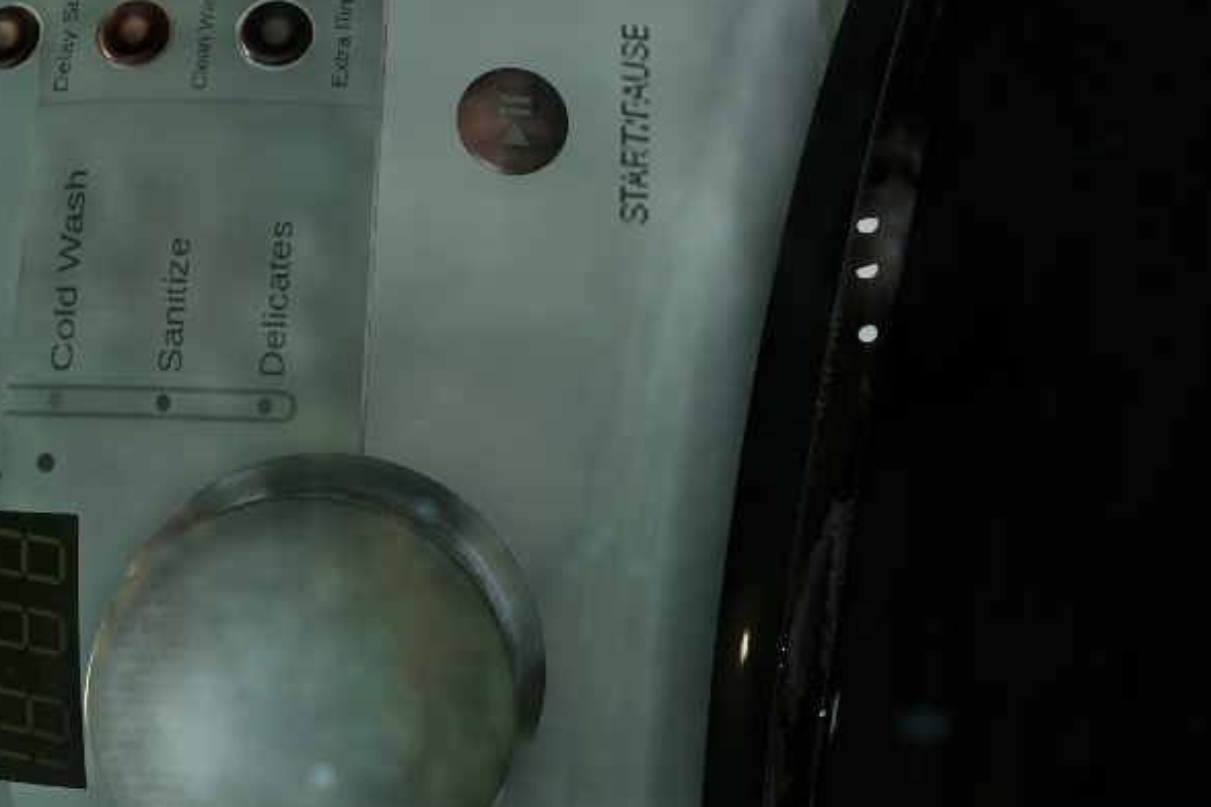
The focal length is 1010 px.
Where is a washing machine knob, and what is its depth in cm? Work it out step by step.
Location: (270, 637)
Endpoints: (84, 706), (516, 706)
Span in pixels = 516 - 84 = 432 px
Real span ≈ 5.0 cm
Depth = focal length · real span / span in pixels = 1010 · 5.0 / 432 = 11.7 cm
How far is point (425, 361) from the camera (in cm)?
13.4
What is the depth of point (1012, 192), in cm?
12.5
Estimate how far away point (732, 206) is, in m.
0.139
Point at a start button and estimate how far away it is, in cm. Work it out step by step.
Location: (499, 112)
Endpoints: (457, 121), (568, 121)
Span in pixels = 568 - 457 = 111 px
Real span ≈ 1.5 cm
Depth = focal length · real span / span in pixels = 1010 · 1.5 / 111 = 13.6 cm
